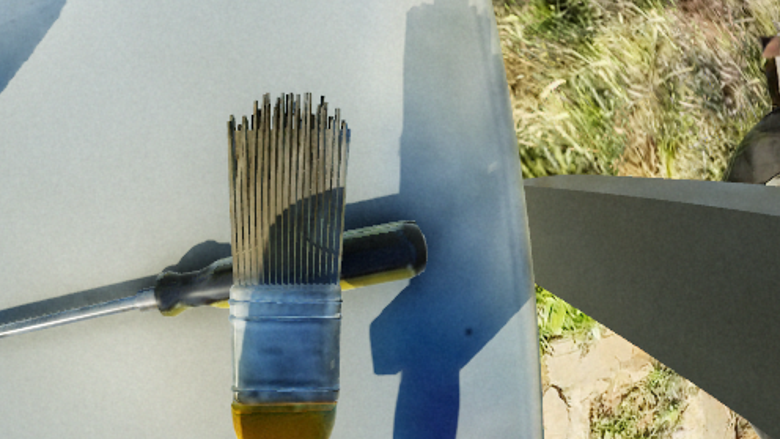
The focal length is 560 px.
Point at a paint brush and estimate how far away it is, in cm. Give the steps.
Position in the image: (299, 370)
Endpoints: (231, 373), (339, 373)
Apparent size = 339 - 231 = 108 px
Physical size ~ 2.6 cm
Distance = focal length * physical size / apparent size = 560 * 2.6 / 108 = 13.5 cm
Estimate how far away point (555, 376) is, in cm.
93.8
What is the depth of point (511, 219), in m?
0.184
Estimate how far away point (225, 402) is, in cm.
19.4
